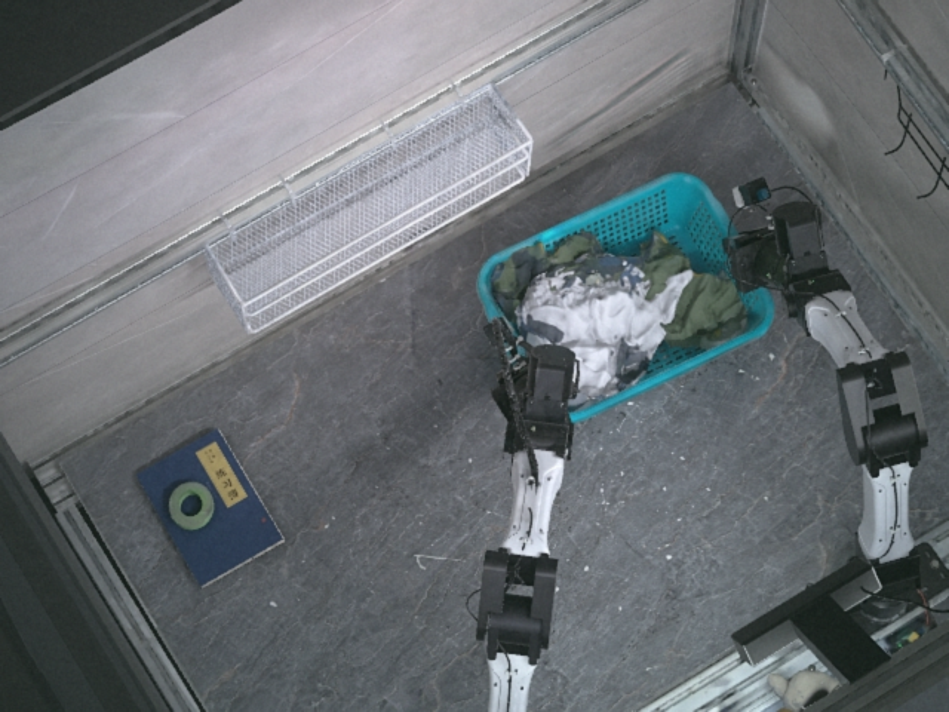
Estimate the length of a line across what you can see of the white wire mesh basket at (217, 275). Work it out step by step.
True size ≈ 45.7 cm
Edge pixels: (222, 294), (521, 122)
Size in pixels = √((521 − 222)² + (294 − 122)²) = 345 px
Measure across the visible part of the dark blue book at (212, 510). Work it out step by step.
True size ≈ 18.7 cm
Edge pixels: (177, 450), (243, 564)
Size in pixels = √((243 − 177)² + (564 − 450)²) = 132 px
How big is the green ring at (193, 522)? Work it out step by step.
True size ≈ 6.6 cm
Edge pixels: (191, 482), (191, 529)
Size in pixels = 529 − 482 = 47 px
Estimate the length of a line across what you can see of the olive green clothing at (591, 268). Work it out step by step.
True size ≈ 27.6 cm
Edge pixels: (491, 286), (682, 252)
Size in pixels = √((682 − 491)² + (286 − 252)²) = 194 px
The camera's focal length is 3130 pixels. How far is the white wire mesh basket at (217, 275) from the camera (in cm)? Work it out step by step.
Distance = focal length × true size / size in pixels = 3130 × 45.7 / 345 = 414.6 cm
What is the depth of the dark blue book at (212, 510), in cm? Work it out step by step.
Distance = focal length × true size / size in pixels = 3130 × 18.7 / 132 = 443.4 cm
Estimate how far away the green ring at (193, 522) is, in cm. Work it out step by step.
Distance = focal length × true size / size in pixels = 3130 × 6.6 / 47 = 439.5 cm
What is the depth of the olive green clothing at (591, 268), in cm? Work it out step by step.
Distance = focal length × true size / size in pixels = 3130 × 27.6 / 194 = 445.3 cm
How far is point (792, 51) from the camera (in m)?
4.38
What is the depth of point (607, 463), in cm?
428.5
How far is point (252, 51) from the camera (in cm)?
361.8
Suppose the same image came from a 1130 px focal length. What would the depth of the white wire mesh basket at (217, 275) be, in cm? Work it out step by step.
Distance = focal length × true size / size in pixels = 1130 × 45.7 / 345 = 149.7 cm
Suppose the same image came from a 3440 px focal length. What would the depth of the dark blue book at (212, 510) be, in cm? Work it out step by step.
Distance = focal length × true size / size in pixels = 3440 × 18.7 / 132 = 487.3 cm
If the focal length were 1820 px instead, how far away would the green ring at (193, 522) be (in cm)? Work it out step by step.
Distance = focal length × true size / size in pixels = 1820 × 6.6 / 47 = 255.6 cm
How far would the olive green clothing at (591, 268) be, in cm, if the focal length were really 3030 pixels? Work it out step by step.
Distance = focal length × true size / size in pixels = 3030 × 27.6 / 194 = 431.1 cm
